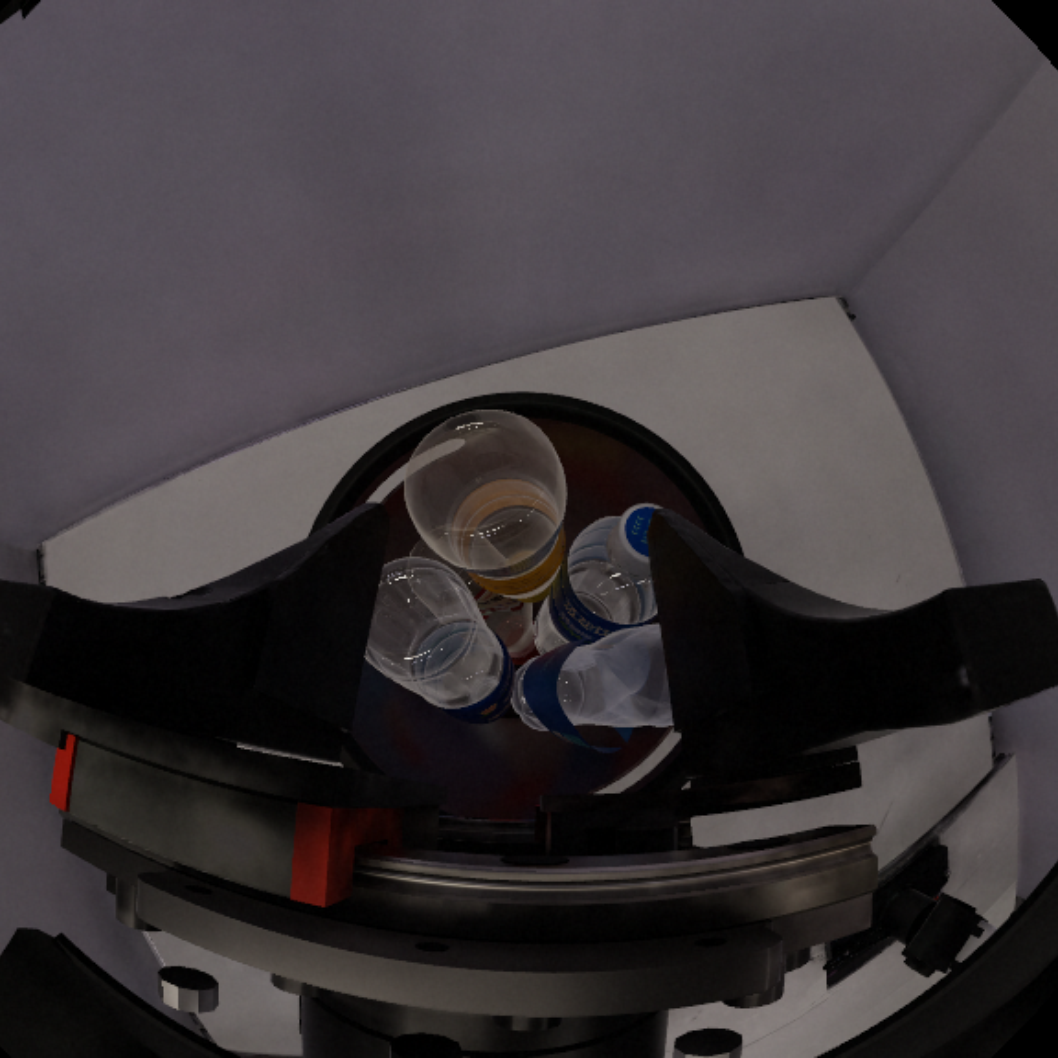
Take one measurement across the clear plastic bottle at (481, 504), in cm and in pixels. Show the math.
Actual span ≈ 6.4 cm
Edge pixels: (405, 504), (565, 504)
Apparent span = 565 − 405 = 160 px
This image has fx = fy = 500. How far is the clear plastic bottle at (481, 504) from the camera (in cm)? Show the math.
Depth = focal length × actual span ÷ apparent span = 500 × 6.4 ÷ 160 = 20.0 cm
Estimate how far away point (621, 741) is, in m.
0.256
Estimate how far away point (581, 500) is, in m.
0.312
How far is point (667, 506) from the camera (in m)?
0.241
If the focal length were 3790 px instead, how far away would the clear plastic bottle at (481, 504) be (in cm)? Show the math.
Depth = focal length × actual span ÷ apparent span = 3790 × 6.4 ÷ 160 = 151.6 cm
